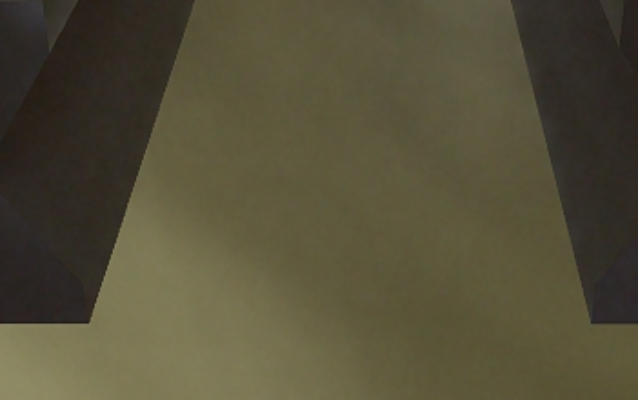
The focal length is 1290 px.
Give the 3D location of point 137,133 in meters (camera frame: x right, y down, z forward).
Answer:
(-0.012, -0.005, 0.088)

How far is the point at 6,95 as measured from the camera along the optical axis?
0.216 feet

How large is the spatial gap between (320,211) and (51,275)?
3.87 inches

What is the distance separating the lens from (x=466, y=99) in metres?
0.162

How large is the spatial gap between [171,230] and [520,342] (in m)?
0.049

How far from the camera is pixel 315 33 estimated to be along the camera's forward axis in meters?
0.160

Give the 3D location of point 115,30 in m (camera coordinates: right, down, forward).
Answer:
(-0.015, -0.012, 0.093)

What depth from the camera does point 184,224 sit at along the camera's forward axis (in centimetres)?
17.0

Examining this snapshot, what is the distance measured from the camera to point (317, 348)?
0.175 meters

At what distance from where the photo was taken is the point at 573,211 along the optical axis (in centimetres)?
7.8

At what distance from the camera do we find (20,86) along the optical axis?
0.215 ft

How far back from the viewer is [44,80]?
3.14 inches

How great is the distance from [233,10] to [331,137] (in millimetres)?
20

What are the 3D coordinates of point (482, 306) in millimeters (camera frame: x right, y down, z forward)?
(22, 14, 172)

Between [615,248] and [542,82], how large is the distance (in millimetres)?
25

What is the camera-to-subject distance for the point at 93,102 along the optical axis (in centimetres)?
8.4

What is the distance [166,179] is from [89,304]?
9.6 centimetres
